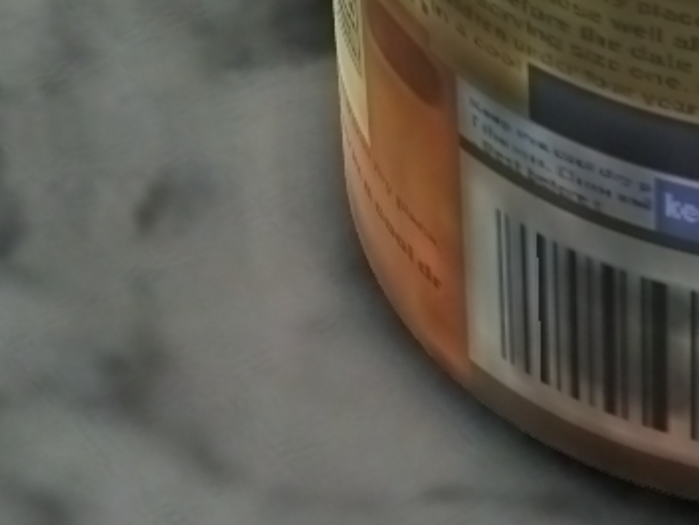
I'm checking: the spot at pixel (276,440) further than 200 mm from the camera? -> yes
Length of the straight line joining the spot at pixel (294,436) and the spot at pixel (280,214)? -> 24 mm
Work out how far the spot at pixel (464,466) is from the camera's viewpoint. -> 417 mm
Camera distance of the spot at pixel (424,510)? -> 414 mm
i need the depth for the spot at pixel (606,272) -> 396 mm
